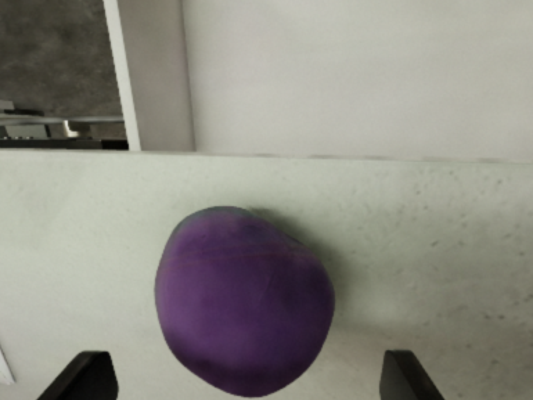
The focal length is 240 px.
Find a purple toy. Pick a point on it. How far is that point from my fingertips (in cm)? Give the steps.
Where the fingertips would meet: at (251, 336), depth ≈ 8.7 cm
Purple toy: at (236, 338), depth ≈ 8.1 cm
Ahead = object depth - fingertip depth = 8.1 - 8.7 = -0.6 cm
Right of the fingertips ≈ -0.5 cm
Down from the fingertips ≈ -0.2 cm
Straight-line distance = √(ahead² + right² + down²) = √((-0.6)² + (-0.5)² + (-0.2)²) = 0.8 cm
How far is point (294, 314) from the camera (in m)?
0.086
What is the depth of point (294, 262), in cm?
9.5
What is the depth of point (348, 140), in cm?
25.3
